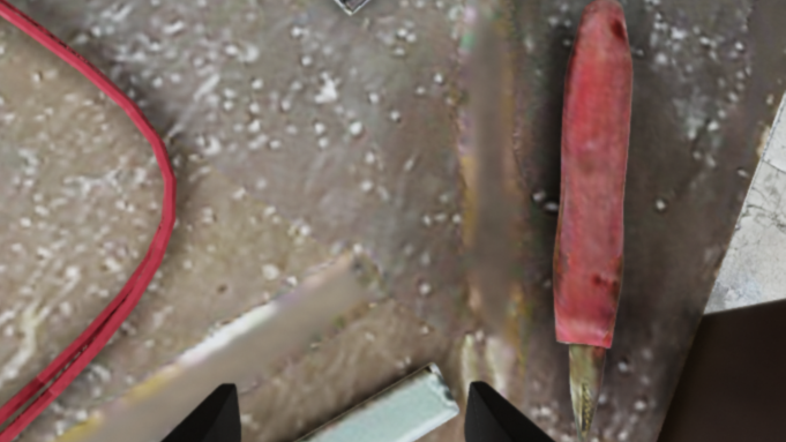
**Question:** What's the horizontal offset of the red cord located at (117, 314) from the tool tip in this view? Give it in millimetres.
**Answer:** Left 64 mm.

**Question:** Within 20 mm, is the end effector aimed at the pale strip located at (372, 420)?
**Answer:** No.

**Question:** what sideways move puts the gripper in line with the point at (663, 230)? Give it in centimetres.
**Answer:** Right 10.7 cm.

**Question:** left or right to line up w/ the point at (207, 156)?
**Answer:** Left.

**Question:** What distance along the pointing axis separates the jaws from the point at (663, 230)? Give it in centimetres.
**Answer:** 7.9 cm.

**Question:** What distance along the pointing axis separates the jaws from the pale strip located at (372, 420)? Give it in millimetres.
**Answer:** 29 mm.

